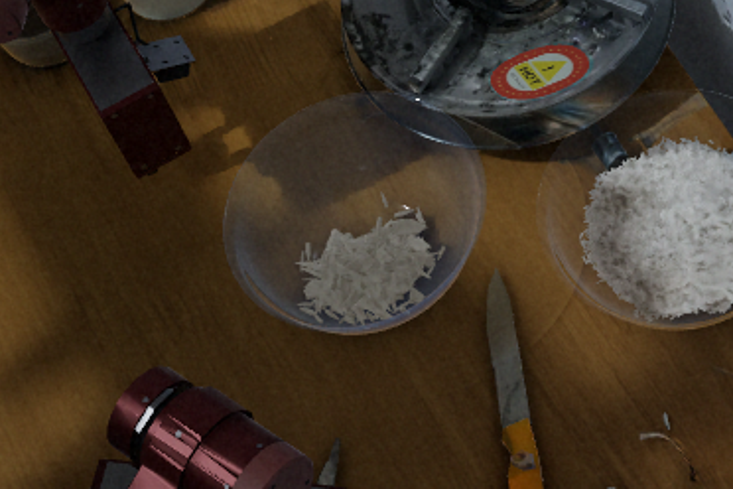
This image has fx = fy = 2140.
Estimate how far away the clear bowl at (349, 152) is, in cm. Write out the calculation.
Real size ≈ 18.6 cm
Opposite edges: (288, 323), (421, 100)
Apparent size = sqrt((421 - 288)^2 + (323 - 100)^2) = 260 px
Depth = focal length * real size / apparent size = 2140 * 18.6 / 260 = 153.1 cm
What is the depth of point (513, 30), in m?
1.597
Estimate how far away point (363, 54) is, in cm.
160.1
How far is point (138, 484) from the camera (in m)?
1.127
